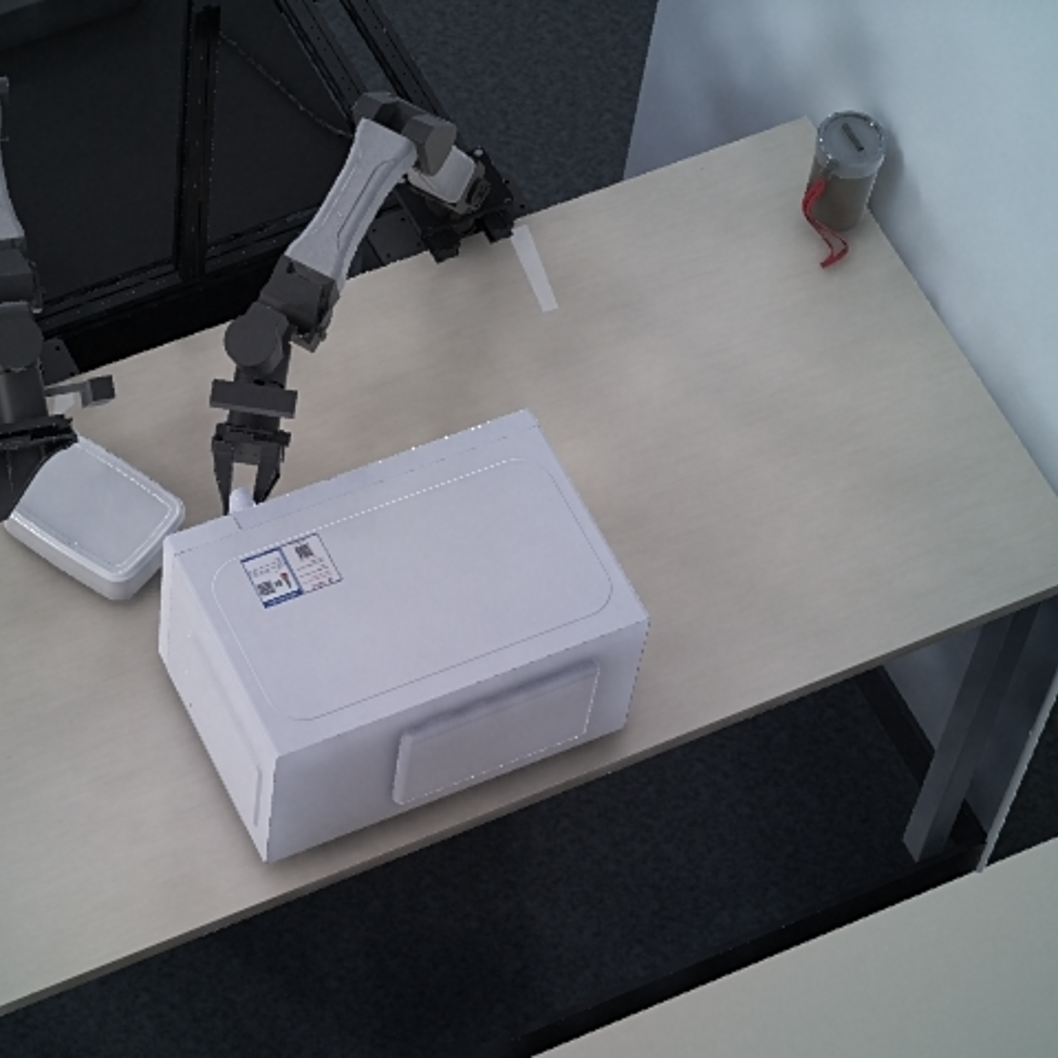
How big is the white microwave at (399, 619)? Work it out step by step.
Physical size ≈ 48.9 cm
Endpoints: (183, 703), (606, 540)
Size in the image = √((606 − 183)² + (703 − 540)²) = 453 px
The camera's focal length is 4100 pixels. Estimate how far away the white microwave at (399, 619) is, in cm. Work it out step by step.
Distance = focal length × physical size ÷ size in the image = 4100 × 48.9 ÷ 453 = 442.6 cm
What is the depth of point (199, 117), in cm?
457.2
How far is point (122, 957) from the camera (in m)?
4.345
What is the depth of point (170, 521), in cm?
455.9
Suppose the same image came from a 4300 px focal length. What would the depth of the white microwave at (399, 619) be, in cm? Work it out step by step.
Distance = focal length × physical size ÷ size in the image = 4300 × 48.9 ÷ 453 = 464.2 cm
